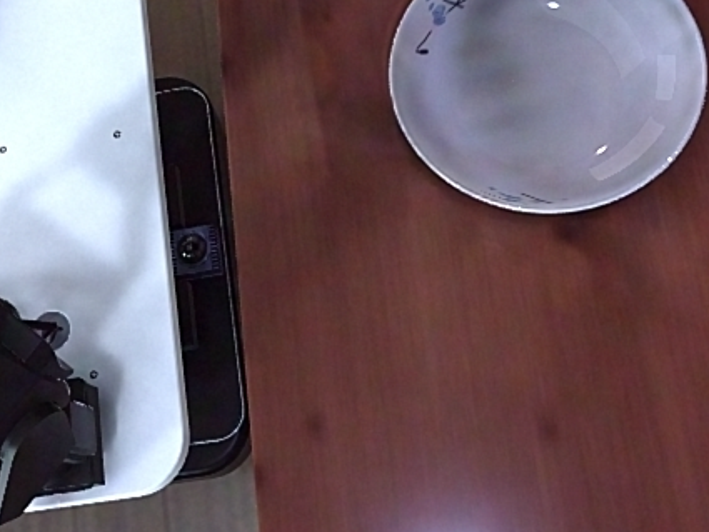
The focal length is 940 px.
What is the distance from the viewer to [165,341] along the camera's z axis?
1.865ft

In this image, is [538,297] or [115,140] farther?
[115,140]

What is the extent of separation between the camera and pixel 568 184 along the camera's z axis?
0.57 meters

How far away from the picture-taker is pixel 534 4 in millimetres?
602

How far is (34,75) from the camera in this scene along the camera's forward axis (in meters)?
0.62

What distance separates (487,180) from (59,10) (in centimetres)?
31.8

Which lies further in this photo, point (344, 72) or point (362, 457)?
point (344, 72)

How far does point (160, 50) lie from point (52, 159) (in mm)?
905

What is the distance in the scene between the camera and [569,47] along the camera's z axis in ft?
1.96

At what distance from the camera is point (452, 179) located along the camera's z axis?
54.5cm

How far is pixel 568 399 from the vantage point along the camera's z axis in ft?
1.79

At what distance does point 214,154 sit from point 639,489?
2.876 ft

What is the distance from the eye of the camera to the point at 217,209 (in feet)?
4.11

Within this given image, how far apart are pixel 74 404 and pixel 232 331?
0.70 metres

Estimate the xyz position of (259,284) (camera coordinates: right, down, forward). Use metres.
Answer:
(-0.060, 0.011, 0.578)

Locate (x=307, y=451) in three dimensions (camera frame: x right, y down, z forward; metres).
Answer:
(-0.028, 0.108, 0.550)
